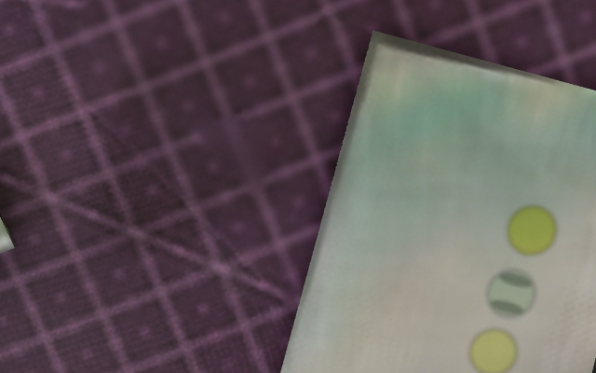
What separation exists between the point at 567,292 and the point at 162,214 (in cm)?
6.3

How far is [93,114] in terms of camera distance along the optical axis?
0.092m

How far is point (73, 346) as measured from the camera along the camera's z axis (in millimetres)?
96

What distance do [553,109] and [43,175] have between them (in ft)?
0.253

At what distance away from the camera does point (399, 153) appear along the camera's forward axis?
9.0cm

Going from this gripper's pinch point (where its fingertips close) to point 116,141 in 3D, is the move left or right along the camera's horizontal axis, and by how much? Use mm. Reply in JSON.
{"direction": "left", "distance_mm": 25}

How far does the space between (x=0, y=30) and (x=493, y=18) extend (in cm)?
7.3

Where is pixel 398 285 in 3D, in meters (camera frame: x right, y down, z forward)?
(0.015, 0.015, 0.092)

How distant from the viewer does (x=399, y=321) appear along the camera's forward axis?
9.3cm

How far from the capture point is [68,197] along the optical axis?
0.093m

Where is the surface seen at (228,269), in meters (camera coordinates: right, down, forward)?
(-0.011, 0.013, 0.095)

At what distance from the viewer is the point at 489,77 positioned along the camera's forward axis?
89 mm

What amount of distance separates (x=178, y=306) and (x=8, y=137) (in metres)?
0.036

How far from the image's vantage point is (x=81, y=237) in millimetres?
94

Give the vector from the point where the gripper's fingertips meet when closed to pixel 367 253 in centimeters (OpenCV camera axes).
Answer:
(1.3, -0.4, 2.5)

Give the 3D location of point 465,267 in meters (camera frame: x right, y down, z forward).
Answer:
(0.025, 0.012, 0.092)

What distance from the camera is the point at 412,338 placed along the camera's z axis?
3.68 inches

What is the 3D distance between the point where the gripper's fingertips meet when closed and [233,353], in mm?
33

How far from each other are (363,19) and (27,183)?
57mm

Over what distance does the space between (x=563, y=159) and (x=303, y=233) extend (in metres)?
0.041

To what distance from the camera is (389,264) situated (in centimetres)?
9.2
